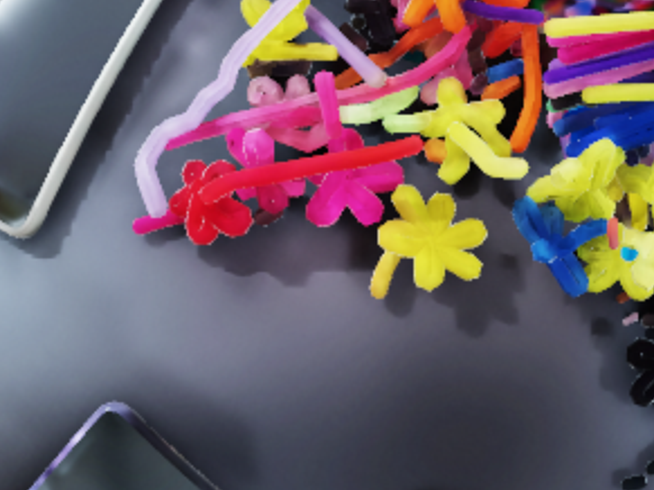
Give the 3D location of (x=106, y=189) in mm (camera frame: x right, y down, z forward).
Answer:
(-92, -22, 232)

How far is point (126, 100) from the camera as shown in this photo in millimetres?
237

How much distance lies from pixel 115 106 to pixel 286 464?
6.46 inches

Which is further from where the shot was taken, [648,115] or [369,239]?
[369,239]

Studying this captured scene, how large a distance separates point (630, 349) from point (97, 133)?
0.238 meters

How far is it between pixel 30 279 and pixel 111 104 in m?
0.083

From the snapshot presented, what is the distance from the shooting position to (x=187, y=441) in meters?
0.218

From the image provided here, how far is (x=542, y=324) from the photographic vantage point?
0.725 ft

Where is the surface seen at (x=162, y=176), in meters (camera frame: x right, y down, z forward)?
(-0.068, -0.028, 0.233)

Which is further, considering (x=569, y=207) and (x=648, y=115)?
(x=569, y=207)

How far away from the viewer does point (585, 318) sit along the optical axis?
221mm

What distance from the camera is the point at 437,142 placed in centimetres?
22.3

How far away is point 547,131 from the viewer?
231 millimetres

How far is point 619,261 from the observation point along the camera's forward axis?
0.200 metres

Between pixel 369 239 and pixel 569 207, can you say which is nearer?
pixel 569 207

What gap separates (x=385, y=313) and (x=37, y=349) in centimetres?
14.6

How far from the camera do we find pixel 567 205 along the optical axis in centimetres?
20.4

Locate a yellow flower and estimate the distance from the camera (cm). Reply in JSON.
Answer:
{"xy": [437, 237], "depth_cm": 20.5}
